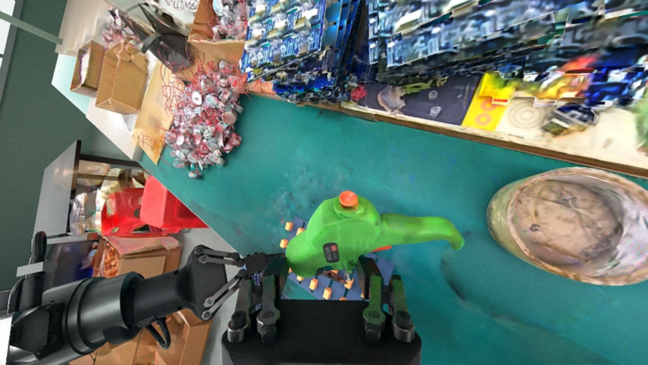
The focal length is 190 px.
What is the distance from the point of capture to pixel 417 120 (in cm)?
22.2

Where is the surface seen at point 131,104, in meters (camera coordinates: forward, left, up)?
(0.597, 0.600, 0.243)

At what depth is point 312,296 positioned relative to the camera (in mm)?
288

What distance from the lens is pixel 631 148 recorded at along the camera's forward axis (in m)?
0.147

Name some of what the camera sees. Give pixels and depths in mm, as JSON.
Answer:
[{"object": "blue board panel", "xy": [283, 51], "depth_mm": 173}, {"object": "green soldering gun", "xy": [335, 249], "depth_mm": 152}, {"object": "brown cardboard box", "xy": [126, 78], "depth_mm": 585}, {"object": "round container", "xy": [582, 235], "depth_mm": 165}]

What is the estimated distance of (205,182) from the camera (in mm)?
453

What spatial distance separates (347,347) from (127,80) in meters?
0.879

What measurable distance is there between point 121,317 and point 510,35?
0.399m

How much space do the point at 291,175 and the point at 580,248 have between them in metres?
0.330

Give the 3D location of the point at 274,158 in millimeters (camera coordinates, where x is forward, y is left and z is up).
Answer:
(355, 92, 44)

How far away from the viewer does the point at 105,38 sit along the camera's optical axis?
0.684 meters

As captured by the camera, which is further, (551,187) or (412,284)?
(412,284)

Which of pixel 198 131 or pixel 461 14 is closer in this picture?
pixel 461 14

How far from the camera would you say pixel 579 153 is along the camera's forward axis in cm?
16.0

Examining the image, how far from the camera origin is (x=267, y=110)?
378 mm

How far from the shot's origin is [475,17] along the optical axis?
0.116 m

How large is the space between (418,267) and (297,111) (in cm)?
29.9

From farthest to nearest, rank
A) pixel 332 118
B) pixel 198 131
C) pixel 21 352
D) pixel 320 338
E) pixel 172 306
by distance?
pixel 198 131
pixel 332 118
pixel 172 306
pixel 21 352
pixel 320 338
